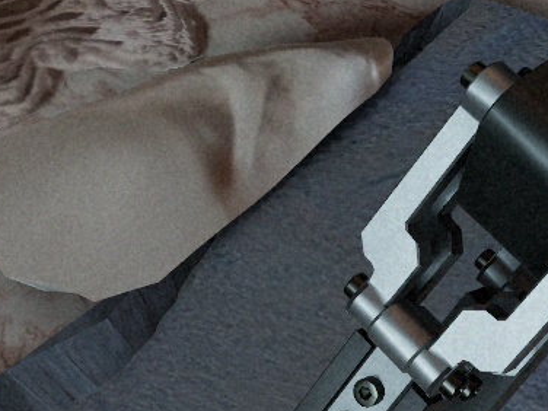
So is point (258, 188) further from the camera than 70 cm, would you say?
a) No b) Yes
a)
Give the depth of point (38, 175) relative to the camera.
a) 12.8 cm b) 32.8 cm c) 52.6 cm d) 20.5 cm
c)
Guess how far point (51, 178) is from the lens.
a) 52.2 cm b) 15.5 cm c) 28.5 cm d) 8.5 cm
a)
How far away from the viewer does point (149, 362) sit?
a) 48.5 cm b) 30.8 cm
a)
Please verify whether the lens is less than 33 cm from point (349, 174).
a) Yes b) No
b)
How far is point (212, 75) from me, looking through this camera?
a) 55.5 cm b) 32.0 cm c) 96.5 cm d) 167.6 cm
a)
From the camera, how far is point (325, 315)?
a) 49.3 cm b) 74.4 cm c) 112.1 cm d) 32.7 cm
a)
